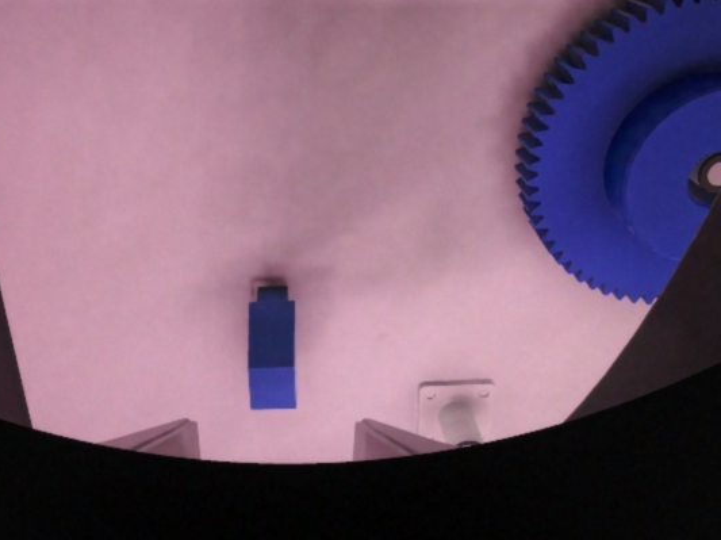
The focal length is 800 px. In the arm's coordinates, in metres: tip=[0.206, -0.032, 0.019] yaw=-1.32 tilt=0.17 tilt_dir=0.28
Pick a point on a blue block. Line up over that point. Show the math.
Blue block: pixel (280, 343)
Spot straight below the gripper: (278, 368)
Offset right in the picture: about 0.000 m
Offset up in the picture: about 0.003 m
Picture right, in the arm's axes = (cos(yaw), sin(yaw)) = (cos(-1.32), sin(-1.32)) = (0.248, -0.969)
Picture up, in the arm's axes = (-sin(yaw), cos(yaw)) = (0.969, 0.248)
Move = offset right * picture right + offset up * picture up = 0.000 * (0.248, -0.969) + 0.003 * (0.969, 0.248) = (0.003, 0.001) m
Goal = tip + move = (0.206, -0.032) + (0.003, 0.001) = (0.209, -0.031) m
Distance to move = sqrt(0.003^2 + 0.001^2) = 0.003 m
Lined up already (within 0.02 m)? 0.003 < 0.02, so yes
